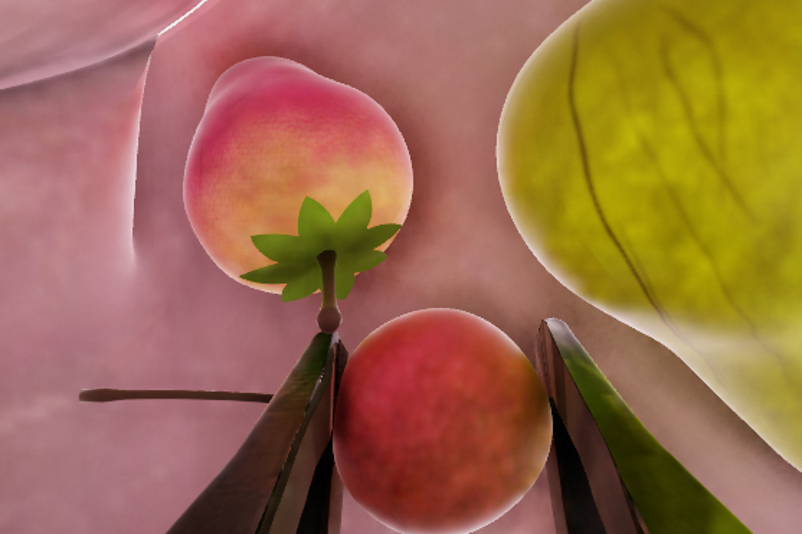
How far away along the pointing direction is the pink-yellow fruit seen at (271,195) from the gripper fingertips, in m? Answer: Approximately 0.017 m
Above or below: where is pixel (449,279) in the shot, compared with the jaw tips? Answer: Above
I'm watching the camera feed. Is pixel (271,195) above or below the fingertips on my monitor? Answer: Above
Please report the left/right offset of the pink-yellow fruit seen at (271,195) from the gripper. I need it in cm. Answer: Left 3.3 cm
